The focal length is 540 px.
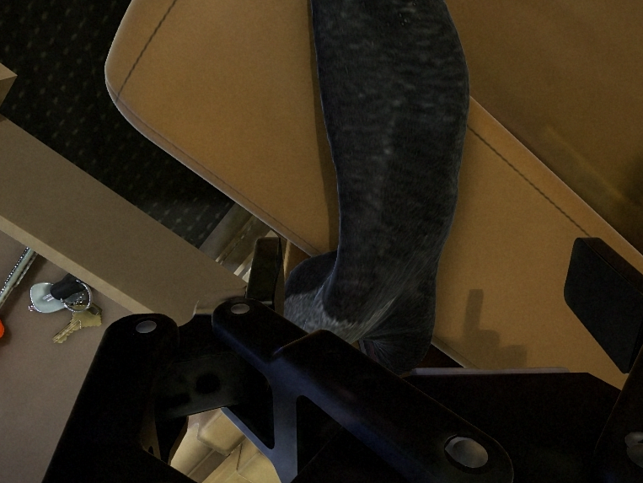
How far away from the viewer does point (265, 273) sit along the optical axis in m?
0.14

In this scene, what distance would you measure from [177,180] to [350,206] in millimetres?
825

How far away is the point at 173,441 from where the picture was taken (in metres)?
0.11

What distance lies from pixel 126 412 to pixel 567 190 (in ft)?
0.74

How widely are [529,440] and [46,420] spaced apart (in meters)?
0.51

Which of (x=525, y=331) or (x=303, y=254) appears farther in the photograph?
(x=303, y=254)

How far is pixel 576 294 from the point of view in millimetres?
158

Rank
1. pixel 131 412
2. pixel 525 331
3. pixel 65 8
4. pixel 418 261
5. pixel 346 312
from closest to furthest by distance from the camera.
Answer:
pixel 131 412, pixel 346 312, pixel 418 261, pixel 525 331, pixel 65 8

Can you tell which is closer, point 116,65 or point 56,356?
point 116,65

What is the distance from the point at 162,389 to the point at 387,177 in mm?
110

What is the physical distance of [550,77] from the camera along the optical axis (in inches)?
17.95

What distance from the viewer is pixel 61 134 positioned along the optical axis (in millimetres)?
928

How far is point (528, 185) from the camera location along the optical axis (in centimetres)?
24.4

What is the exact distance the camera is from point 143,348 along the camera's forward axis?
0.10 m

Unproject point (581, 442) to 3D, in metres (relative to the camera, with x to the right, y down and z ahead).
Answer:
(0.040, 0.031, 0.084)

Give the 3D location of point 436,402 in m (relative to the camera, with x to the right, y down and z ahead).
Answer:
(0.018, 0.025, 0.083)

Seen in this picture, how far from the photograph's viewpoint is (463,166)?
0.786ft
